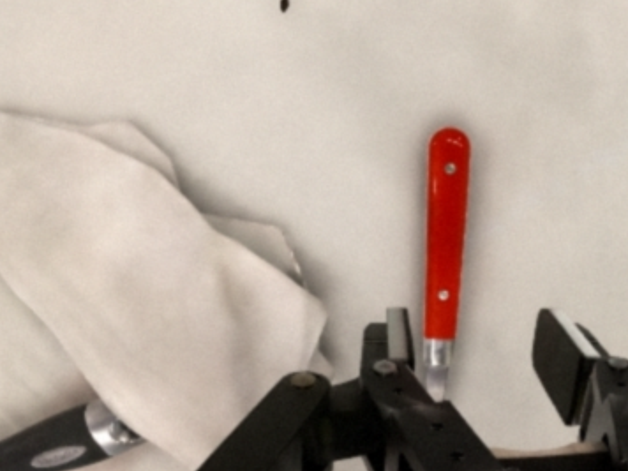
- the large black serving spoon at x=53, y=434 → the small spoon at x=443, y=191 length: 21 cm.
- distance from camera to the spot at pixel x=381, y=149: 21 cm.
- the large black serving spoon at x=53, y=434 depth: 22 cm.
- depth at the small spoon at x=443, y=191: 20 cm.
